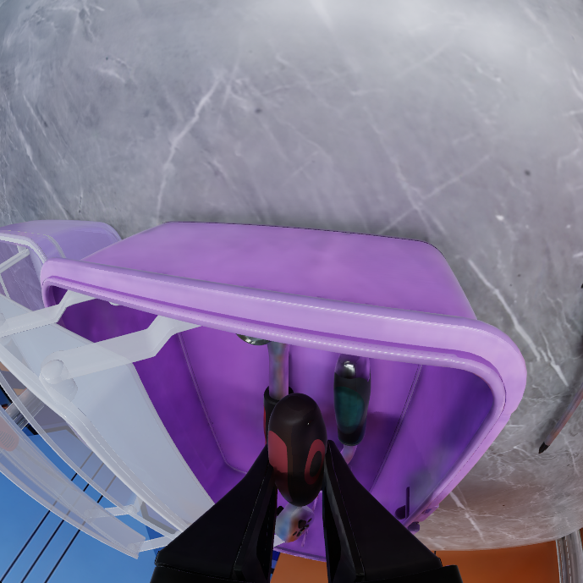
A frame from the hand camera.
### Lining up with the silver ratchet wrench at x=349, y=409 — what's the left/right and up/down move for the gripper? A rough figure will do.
2cm to the right and 1cm up should do it.

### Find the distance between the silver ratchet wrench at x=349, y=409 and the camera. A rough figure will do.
Its depth is about 13cm.

